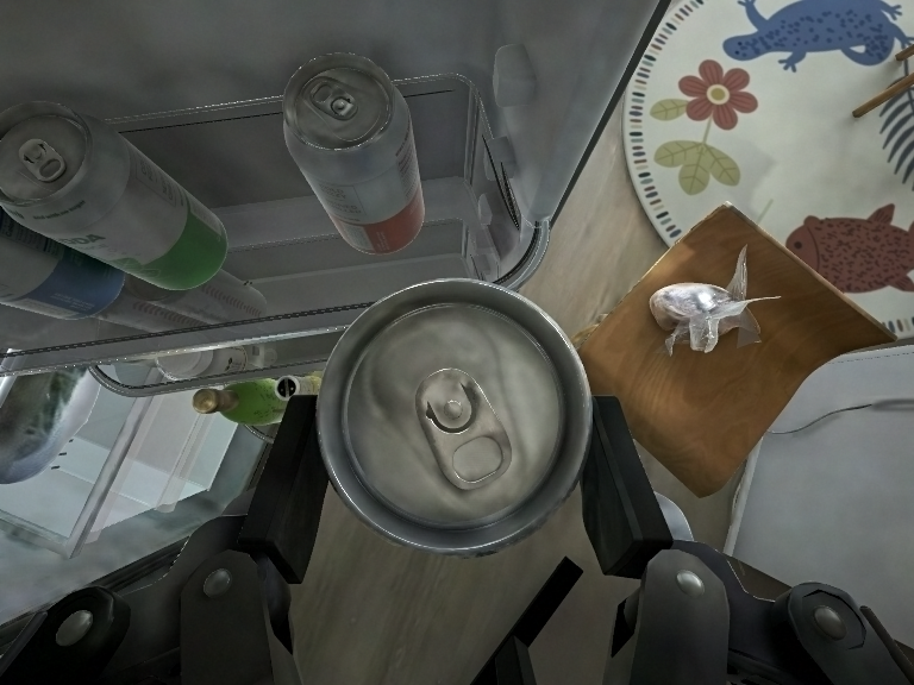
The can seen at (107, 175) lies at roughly 21 centimeters from the camera.
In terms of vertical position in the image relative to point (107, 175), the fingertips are further down.
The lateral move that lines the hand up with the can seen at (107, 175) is 17 centimeters to the left.
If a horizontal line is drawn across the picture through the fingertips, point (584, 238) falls above it.
